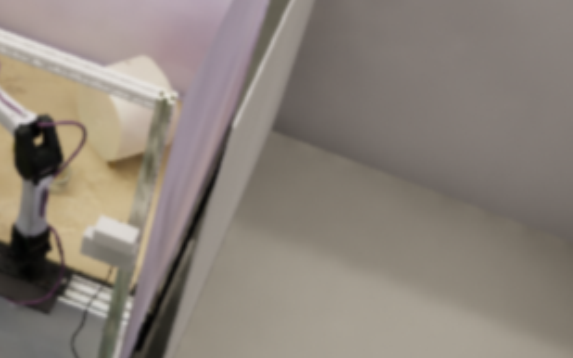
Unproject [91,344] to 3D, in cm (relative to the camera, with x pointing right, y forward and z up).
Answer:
(-45.9, 288.3, -39.0)

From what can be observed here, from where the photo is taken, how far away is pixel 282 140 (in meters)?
3.52

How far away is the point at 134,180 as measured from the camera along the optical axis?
129.10 inches

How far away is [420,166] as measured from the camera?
3.48m

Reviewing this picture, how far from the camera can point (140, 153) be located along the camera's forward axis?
3.35 meters

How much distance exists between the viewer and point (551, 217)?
11.433ft

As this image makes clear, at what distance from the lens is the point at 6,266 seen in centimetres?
296.1

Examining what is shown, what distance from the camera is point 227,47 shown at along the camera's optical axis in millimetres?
2569

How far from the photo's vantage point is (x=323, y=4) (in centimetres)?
320.6

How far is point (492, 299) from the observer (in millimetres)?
3305

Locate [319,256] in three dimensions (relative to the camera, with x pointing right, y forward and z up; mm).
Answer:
(87, 3257, -205)

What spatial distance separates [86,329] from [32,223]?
290 mm

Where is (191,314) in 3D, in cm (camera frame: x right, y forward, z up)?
(-23.1, 301.0, -33.2)

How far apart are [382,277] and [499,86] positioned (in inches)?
22.68
